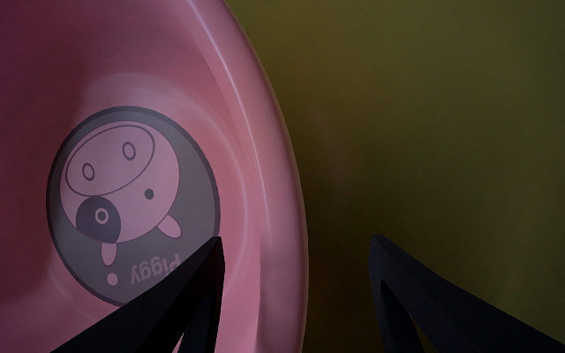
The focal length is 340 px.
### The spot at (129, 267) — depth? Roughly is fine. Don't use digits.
Ten inches.

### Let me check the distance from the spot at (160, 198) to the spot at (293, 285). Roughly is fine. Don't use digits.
Seven inches.

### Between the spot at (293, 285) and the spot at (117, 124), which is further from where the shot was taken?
The spot at (117, 124).

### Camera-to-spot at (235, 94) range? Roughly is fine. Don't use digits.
Four inches.

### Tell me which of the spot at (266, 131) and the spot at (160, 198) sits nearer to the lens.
The spot at (266, 131).

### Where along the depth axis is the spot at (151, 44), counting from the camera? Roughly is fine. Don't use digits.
Nine inches.

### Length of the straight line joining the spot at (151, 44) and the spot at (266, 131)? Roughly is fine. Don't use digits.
Seven inches.

